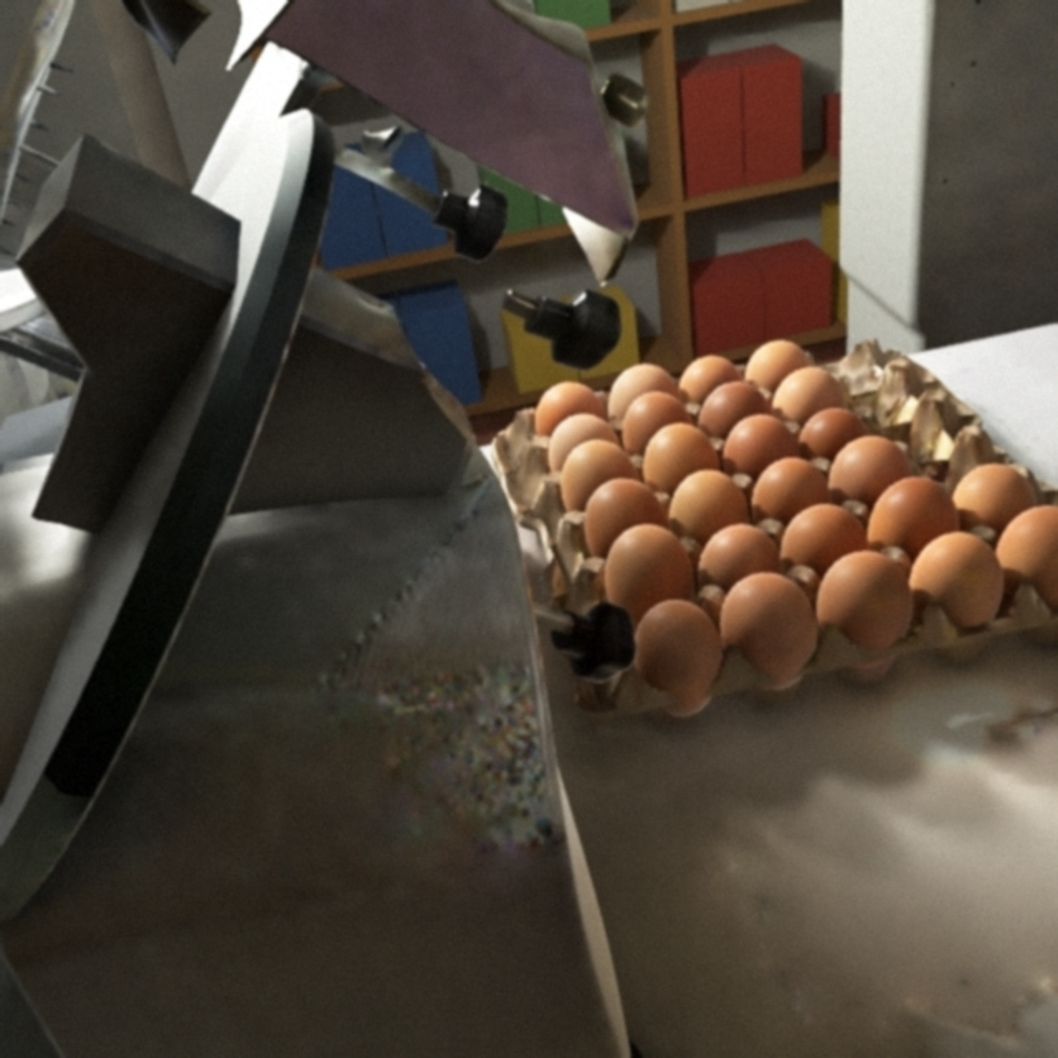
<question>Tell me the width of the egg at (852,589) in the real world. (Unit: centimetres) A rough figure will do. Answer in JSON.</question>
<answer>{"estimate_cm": 4}</answer>
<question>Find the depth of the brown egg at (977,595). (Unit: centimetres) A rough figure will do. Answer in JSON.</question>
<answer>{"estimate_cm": 54}</answer>
